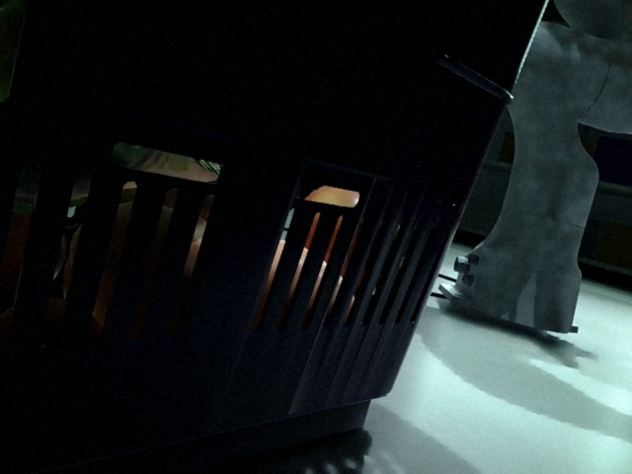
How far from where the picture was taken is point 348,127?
0.272m

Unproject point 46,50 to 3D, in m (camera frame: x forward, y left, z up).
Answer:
(0.173, 0.066, 0.045)

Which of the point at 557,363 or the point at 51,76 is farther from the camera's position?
the point at 557,363

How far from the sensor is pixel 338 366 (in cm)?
32.5

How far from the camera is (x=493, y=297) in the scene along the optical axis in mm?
924

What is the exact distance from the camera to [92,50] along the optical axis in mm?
181

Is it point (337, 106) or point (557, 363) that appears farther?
point (557, 363)

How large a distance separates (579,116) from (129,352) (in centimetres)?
84.0

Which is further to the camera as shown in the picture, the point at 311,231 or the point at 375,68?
the point at 311,231

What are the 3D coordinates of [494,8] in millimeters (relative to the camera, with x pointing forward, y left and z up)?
(320, -80, 103)

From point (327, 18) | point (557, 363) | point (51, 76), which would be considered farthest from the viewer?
point (557, 363)

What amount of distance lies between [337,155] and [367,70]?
0.034 m

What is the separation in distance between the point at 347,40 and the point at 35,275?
0.134m

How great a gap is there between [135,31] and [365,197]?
133mm

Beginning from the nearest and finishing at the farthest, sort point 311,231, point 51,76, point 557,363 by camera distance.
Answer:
point 51,76 → point 311,231 → point 557,363

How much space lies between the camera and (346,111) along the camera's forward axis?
0.877ft

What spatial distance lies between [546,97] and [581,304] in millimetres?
1047

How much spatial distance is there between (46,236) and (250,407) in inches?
4.96

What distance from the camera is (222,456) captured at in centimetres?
28.8

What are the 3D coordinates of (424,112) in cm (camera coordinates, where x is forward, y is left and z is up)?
(30.7, -4.7, 5.4)

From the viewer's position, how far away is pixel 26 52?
169 mm

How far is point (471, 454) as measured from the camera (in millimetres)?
392

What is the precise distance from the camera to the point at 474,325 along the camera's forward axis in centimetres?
91.1
